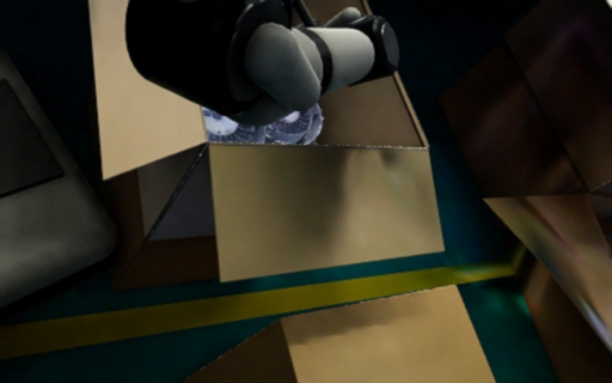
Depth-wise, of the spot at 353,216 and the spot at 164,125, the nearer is the spot at 164,125.
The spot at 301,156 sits 0.627 metres from the camera.
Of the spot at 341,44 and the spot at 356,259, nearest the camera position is the spot at 341,44.
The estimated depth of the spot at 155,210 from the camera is 0.711 metres.
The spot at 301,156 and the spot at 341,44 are 0.201 metres apart.
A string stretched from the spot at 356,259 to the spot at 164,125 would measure 0.280 metres.
